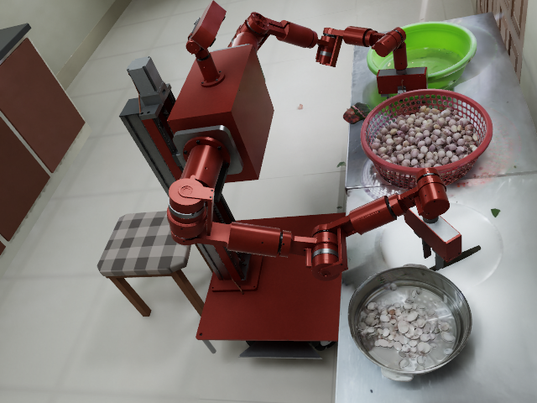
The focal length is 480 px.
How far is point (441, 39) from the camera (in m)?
1.886
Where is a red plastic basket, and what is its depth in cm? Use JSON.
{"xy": [382, 164], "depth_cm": 141.6}
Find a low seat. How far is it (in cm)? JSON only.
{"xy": [136, 241], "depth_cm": 196.5}
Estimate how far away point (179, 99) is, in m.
1.214
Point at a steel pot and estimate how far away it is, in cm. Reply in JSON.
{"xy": [433, 298], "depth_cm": 121.5}
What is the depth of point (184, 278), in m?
1.930
